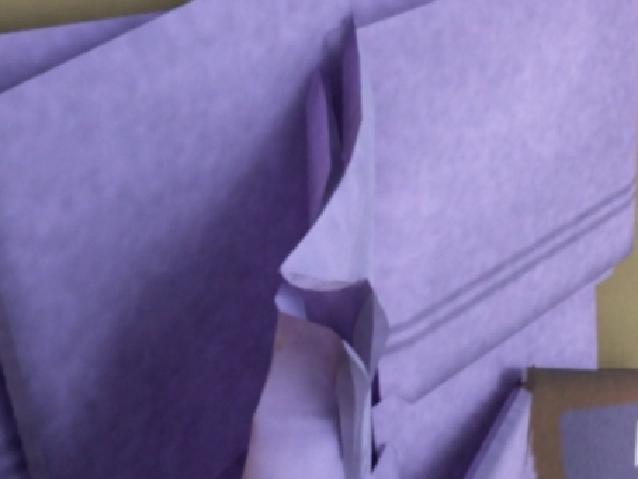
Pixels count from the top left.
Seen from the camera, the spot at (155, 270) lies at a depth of 176mm.
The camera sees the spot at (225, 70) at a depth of 179mm.
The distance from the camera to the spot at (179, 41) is 170mm.
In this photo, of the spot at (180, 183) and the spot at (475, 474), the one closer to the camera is the spot at (180, 183).
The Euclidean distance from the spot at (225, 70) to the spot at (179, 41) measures 11mm.
